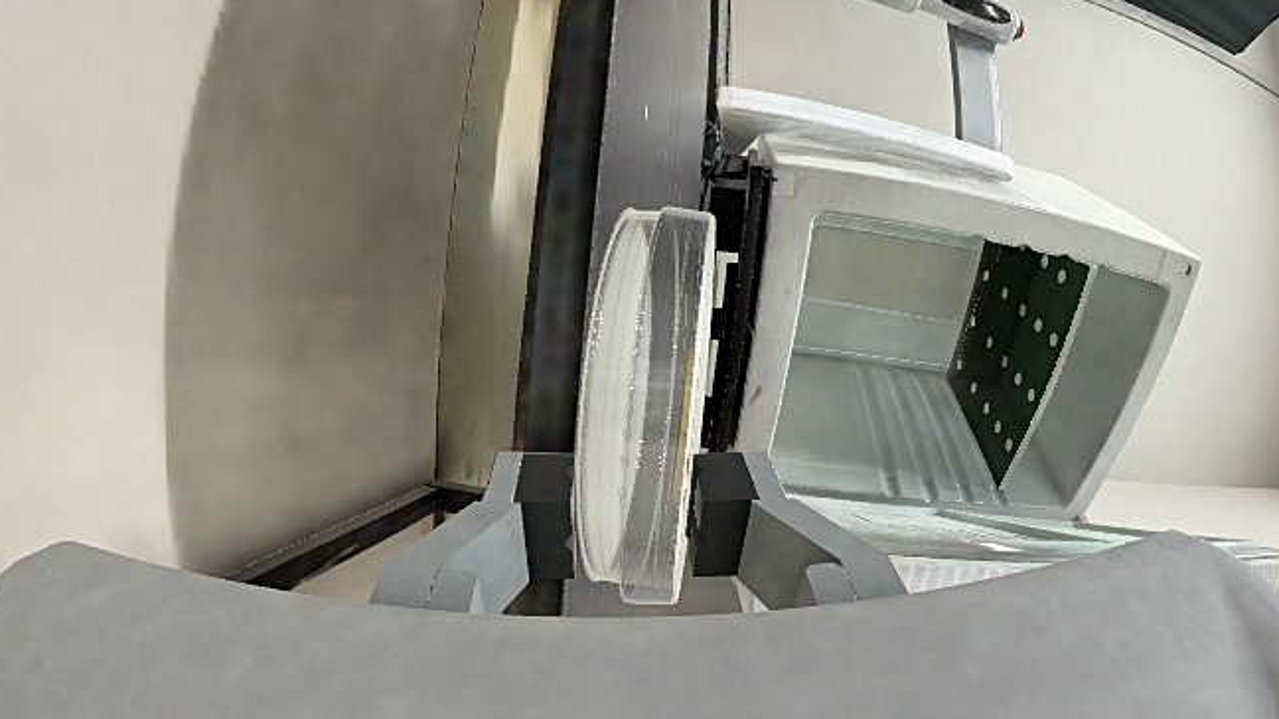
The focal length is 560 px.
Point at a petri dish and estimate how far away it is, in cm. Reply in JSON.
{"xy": [681, 354], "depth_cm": 8.9}
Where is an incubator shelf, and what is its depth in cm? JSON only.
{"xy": [1035, 372], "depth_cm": 44.2}
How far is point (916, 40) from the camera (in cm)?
88.8
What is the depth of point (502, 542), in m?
0.083
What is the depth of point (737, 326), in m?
0.427
